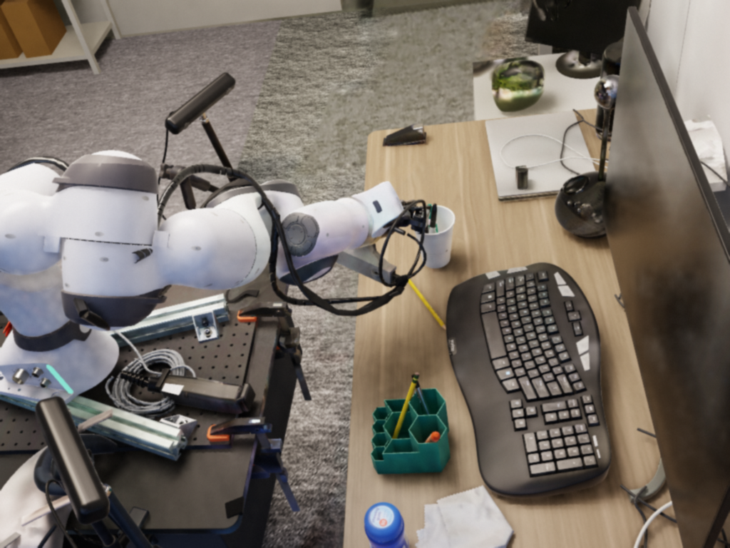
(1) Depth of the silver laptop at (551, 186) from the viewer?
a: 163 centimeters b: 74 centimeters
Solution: a
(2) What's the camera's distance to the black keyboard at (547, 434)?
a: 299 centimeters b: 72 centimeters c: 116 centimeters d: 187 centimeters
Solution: c
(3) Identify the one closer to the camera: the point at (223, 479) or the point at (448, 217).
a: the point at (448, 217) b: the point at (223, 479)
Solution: b
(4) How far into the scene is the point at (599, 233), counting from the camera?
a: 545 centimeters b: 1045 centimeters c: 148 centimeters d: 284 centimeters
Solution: c
